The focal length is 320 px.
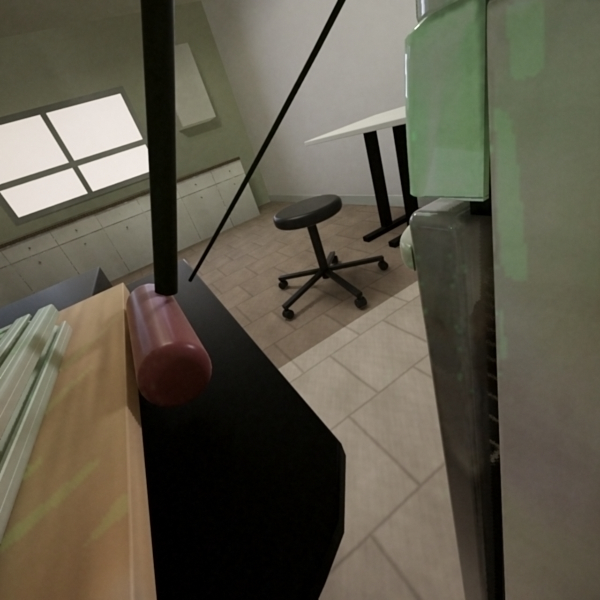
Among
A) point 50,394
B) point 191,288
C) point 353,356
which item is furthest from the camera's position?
point 353,356

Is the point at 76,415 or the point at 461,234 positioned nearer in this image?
the point at 461,234

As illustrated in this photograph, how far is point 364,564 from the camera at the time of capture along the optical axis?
711 millimetres

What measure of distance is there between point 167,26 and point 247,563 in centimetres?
42.9

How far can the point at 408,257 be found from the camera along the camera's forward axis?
21.3cm

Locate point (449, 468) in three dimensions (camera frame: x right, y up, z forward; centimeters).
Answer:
(14.2, -16.0, 30.6)

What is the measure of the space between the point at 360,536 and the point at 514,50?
0.92 metres

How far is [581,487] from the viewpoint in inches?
7.08

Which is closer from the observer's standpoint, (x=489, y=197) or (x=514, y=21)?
(x=514, y=21)

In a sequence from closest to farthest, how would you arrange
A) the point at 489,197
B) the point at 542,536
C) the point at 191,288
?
the point at 489,197
the point at 542,536
the point at 191,288

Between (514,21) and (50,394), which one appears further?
(50,394)

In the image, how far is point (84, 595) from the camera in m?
0.13

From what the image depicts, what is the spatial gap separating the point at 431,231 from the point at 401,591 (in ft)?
2.63

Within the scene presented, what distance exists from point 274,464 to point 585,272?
275 mm

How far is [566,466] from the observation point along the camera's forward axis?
18.1 cm

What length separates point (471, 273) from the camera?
18.5 centimetres

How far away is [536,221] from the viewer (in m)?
0.13

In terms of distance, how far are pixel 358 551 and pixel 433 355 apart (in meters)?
0.73

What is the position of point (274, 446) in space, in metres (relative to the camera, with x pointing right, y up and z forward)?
(-0.025, -0.144, 0.317)

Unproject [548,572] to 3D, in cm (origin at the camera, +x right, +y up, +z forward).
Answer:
(19.1, -20.9, 24.6)

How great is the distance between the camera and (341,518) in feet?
0.84

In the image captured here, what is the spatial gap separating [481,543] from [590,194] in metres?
0.37

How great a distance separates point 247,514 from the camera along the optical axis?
0.27 meters
